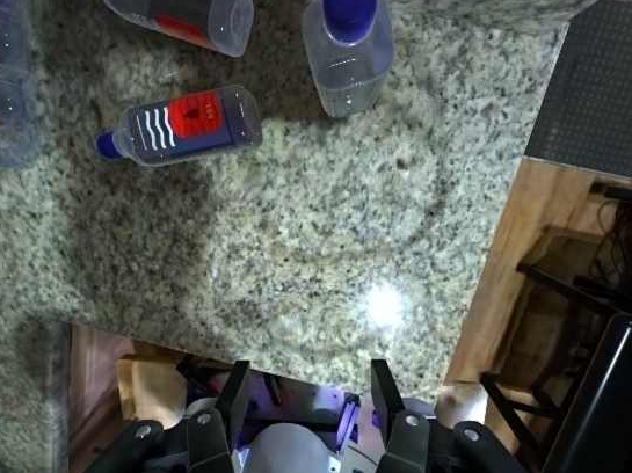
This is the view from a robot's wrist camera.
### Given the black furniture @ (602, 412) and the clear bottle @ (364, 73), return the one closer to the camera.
The clear bottle

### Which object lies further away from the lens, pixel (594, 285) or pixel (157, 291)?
Pixel (594, 285)

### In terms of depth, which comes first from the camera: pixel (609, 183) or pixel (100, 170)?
Pixel (100, 170)

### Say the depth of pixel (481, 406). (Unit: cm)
53.6 centimetres

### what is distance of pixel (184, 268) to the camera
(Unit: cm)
39.6 centimetres

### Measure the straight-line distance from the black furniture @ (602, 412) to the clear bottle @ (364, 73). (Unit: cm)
114.8 centimetres

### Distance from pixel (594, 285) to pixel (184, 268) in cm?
149.4 centimetres

